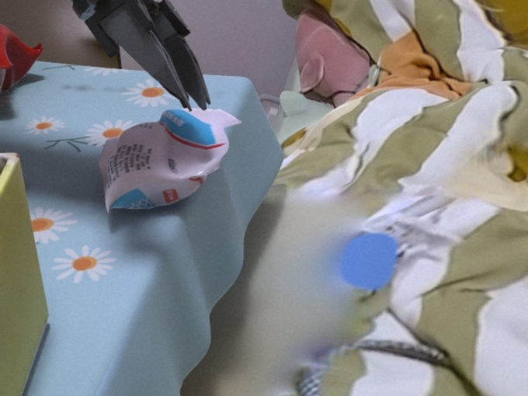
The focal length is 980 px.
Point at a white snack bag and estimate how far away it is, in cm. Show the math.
Position in the image: (200, 144)
Edge pixels: (153, 122), (188, 196)
Span in the image = √((188 - 153)² + (196 - 122)²) = 82 px
Actual span ≈ 7.3 cm
Depth = focal length × actual span / span in the image = 980 × 7.3 / 82 = 87.2 cm
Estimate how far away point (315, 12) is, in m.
1.594
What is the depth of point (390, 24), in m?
1.454
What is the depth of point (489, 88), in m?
1.280
